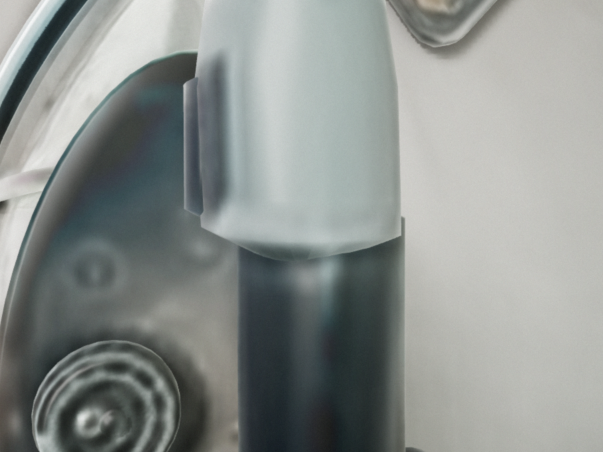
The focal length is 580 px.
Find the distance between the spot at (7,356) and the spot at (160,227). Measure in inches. 1.6
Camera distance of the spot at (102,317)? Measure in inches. 5.1
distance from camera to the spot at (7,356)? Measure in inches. 4.8
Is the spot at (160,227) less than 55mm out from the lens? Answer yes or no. no
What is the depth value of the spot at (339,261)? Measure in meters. 0.080
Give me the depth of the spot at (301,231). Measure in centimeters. 7.3
